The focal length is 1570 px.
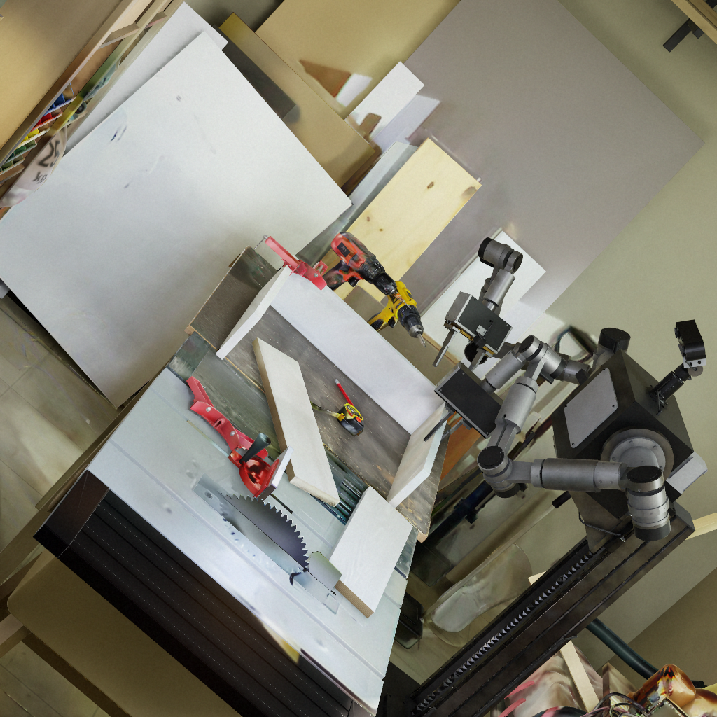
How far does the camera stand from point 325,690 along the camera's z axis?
260.3 centimetres

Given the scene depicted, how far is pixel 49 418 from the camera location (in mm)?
4451

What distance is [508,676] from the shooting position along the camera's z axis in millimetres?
3746

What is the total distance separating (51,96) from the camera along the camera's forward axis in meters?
3.735

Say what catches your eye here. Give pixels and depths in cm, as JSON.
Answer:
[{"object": "white board", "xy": [365, 550], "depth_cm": 304.0}, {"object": "miter gauge", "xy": [263, 479], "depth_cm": 296.2}]

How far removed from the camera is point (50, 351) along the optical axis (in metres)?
4.740

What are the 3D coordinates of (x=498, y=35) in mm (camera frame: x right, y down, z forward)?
(433, -997, 4841)

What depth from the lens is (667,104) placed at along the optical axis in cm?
497.3

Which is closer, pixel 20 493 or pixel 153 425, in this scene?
pixel 153 425

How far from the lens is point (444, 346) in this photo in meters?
3.700

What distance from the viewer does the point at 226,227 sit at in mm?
4680

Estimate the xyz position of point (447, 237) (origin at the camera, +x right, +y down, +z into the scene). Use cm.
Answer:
(28.2, -38.4, 496.0)

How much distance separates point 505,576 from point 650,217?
4.121 feet

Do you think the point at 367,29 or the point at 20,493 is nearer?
the point at 20,493

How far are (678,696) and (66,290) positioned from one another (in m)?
2.186

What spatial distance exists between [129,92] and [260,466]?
198.6 cm

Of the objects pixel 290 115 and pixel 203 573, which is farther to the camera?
pixel 290 115

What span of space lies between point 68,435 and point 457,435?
4.185 ft
